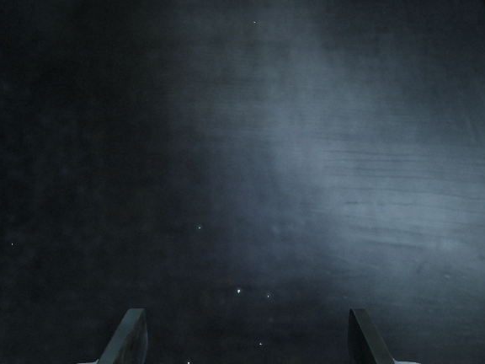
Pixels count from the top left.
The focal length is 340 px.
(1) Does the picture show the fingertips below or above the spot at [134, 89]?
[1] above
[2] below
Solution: 2
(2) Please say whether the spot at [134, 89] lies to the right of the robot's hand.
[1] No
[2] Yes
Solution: 1
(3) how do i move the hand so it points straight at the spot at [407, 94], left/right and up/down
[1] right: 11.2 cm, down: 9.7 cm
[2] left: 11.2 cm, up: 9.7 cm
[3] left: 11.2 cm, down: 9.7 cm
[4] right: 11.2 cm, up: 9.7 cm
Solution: 4
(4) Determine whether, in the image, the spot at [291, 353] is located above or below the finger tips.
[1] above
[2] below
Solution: 2
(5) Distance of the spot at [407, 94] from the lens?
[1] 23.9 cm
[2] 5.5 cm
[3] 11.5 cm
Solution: 1
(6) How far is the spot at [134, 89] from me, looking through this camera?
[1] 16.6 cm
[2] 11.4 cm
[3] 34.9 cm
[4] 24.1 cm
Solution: 4
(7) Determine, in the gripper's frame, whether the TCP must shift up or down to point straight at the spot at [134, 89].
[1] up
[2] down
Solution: 1
